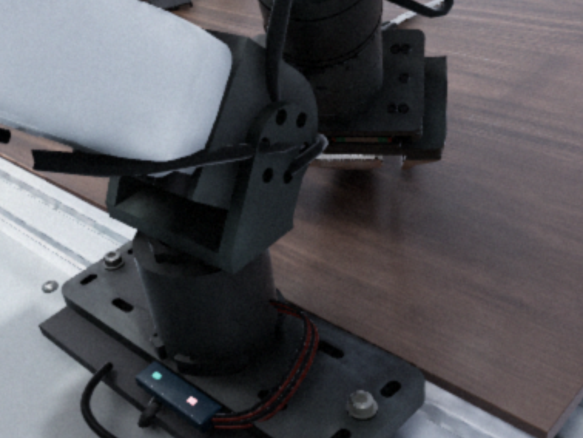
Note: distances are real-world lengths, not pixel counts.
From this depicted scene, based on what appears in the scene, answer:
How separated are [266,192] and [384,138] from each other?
136mm

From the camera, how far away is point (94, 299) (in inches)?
15.24

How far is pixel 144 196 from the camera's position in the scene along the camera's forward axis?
13.05 inches

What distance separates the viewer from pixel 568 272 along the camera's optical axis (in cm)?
39.5

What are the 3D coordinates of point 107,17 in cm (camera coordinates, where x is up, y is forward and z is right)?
(6.3, 22.5, -5.8)

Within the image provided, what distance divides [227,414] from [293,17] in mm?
176

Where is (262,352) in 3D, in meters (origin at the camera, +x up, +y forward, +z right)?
(-0.064, 0.342, -0.014)

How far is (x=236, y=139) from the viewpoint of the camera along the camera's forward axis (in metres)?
0.276

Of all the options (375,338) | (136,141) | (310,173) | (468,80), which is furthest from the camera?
(468,80)

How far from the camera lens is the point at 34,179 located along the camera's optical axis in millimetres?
542

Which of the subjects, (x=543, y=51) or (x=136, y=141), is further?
(x=543, y=51)

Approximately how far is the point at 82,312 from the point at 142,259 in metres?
0.092

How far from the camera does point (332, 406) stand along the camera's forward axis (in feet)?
1.025

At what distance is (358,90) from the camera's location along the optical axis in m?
0.382

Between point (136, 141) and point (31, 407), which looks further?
point (31, 407)

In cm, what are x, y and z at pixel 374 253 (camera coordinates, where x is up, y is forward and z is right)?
(-2.0, 42.4, 4.7)

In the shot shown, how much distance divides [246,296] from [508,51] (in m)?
0.414

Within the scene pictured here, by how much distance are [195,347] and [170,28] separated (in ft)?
0.490

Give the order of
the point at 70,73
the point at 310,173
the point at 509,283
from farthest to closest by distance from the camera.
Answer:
the point at 310,173 → the point at 509,283 → the point at 70,73

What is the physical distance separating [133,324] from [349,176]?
196mm

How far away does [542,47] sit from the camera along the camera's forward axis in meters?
0.634

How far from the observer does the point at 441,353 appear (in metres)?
0.354

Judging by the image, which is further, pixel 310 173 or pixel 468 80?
pixel 468 80
